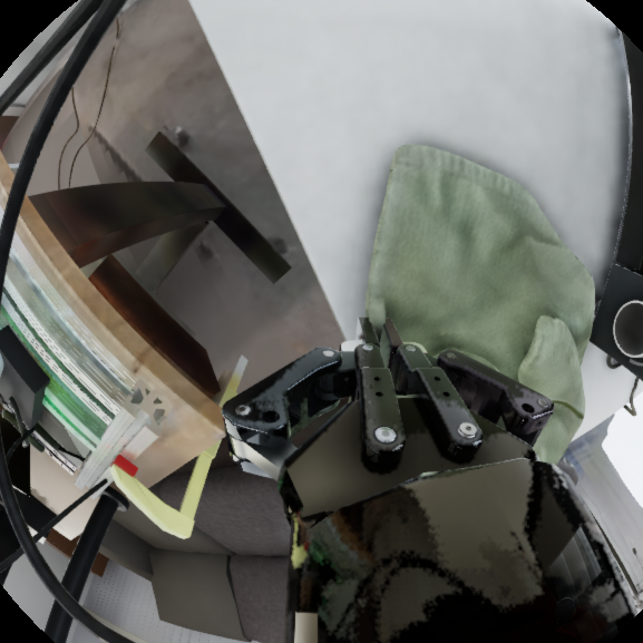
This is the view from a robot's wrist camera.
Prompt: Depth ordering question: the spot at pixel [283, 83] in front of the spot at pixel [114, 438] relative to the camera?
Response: Yes

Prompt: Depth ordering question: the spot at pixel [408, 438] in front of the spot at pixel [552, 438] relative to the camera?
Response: Yes

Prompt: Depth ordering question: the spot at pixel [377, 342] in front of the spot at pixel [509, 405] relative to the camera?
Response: No

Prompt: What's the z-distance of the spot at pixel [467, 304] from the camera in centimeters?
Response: 17.5 cm

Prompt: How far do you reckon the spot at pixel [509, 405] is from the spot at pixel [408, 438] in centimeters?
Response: 4.7 cm

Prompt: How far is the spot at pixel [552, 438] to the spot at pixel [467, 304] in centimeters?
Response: 14.0 cm

